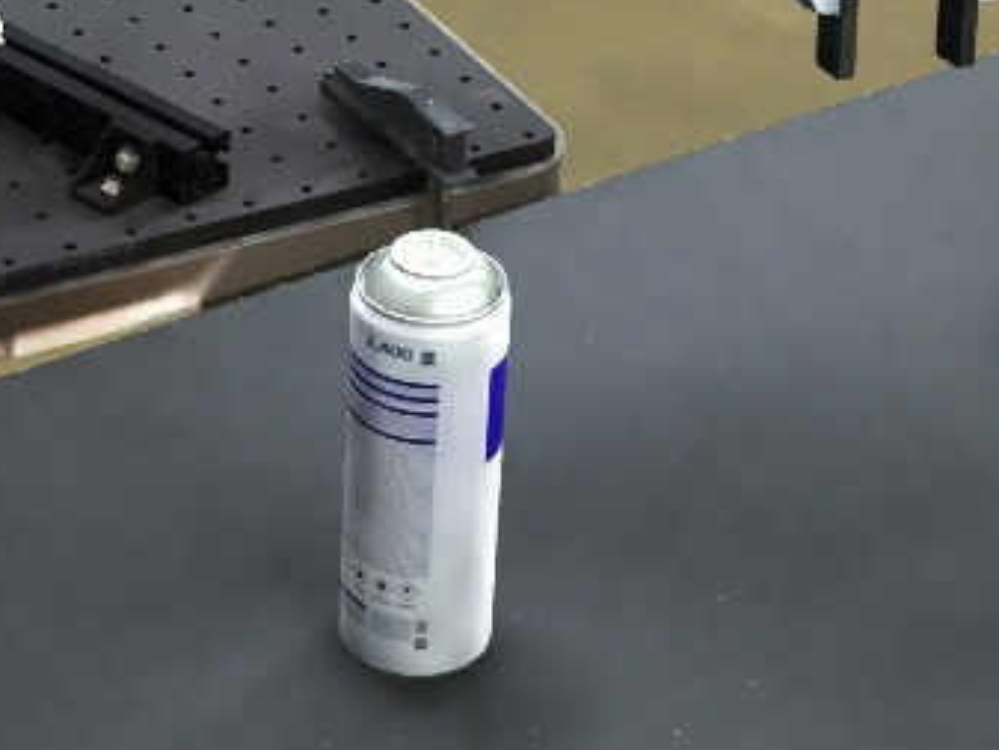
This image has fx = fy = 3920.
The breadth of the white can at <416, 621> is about 0.06 m.
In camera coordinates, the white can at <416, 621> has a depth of 1.53 m.
